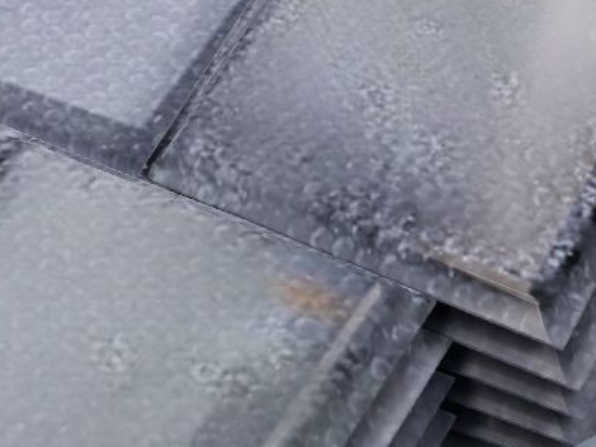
### How far does the camera sit from the surface at x=425, y=48? [centimetres] Leave out the unit.
80.9

### Depth reading at the surface at x=58, y=278? [centimetres] Leave out the unit.
72.6

### What is the depth value of the surface at x=217, y=281? [centimetres] Leave out the unit.
72.5

### Measure the straight-line distance from the surface at x=217, y=281 to the surface at x=5, y=318. [centimetres] Leave out the unit.
7.6

### Measure how far the surface at x=555, y=144 and the surface at x=425, y=48 are from each other. [centimetres] Leave out the unit.
7.2

### How much distance separates the camera from the surface at x=534, y=418? [centimetres] Leave out the unit.
75.2

### How far does the surface at x=477, y=217 lie from the point of view of this shot? [centimetres] Leave out the unit.
74.4

### If you measured straight from the surface at x=534, y=418 to the surface at x=477, y=217 with a ruler, what would you get? [centimetres] Leave out the unit.
7.7

